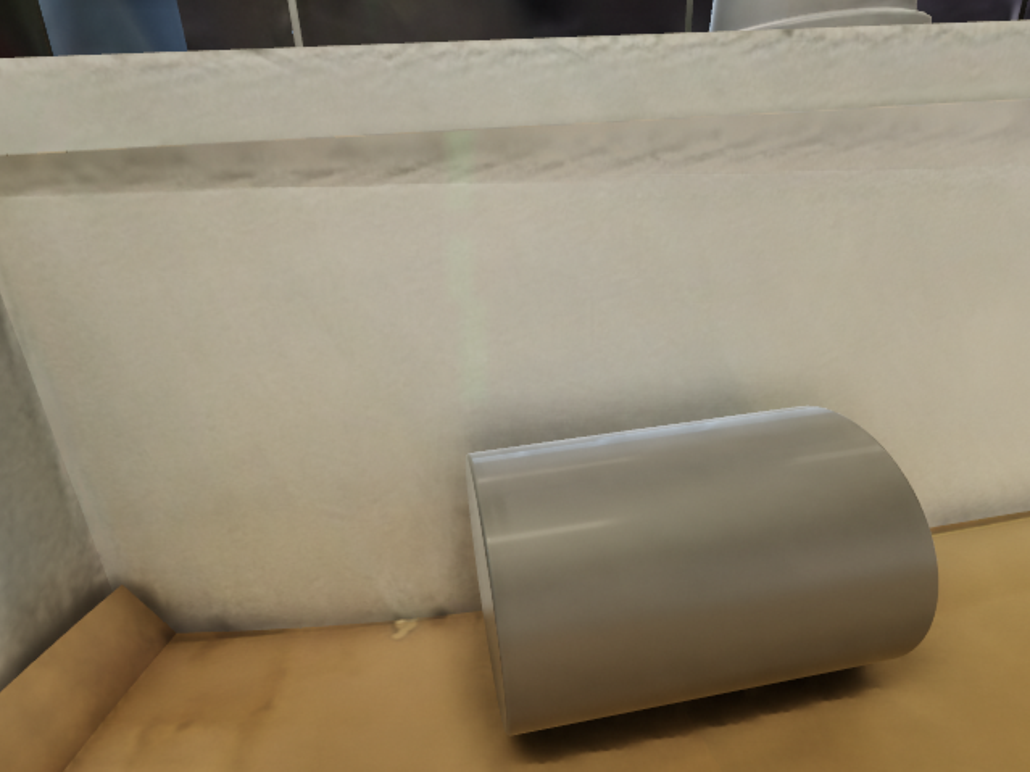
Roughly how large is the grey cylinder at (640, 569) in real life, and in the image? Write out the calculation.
Actual size ≈ 6.2 cm
Endpoints: (480, 596), (926, 521)
Apparent size = √((926 − 480)² + (596 − 521)²) = 452 px
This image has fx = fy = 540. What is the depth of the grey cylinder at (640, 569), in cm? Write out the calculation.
Depth = focal length × actual size ÷ apparent size = 540 × 6.2 ÷ 452 = 7.4 cm
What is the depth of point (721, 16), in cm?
12.9
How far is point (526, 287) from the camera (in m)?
0.096
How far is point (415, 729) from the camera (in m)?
0.087
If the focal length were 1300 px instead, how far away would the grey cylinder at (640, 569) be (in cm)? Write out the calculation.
Depth = focal length × actual size ÷ apparent size = 1300 × 6.2 ÷ 452 = 17.8 cm
